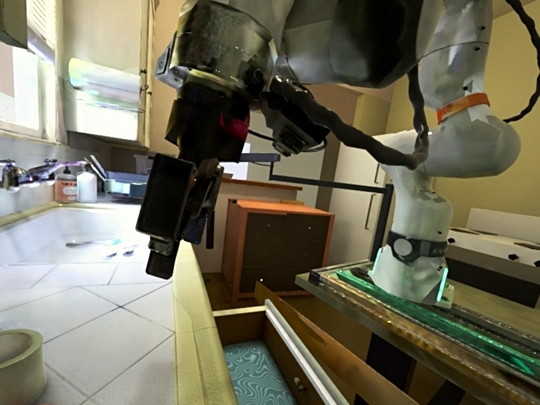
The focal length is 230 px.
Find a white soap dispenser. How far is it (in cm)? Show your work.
Position in the image: (85, 196)
Edge pixels: (87, 172), (87, 202)
Size in pixels = 202 - 172 = 30 px
Real size ≈ 14.3 cm
Depth = focal length * real size / size in pixels = 230 * 14.3 / 30 = 109.6 cm
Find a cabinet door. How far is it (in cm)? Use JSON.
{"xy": [146, 11], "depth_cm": 142.8}
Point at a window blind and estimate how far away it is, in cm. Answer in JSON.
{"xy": [47, 32], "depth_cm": 94.5}
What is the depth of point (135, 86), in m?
1.105
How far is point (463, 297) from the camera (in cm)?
77.1
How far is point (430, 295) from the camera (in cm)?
50.7
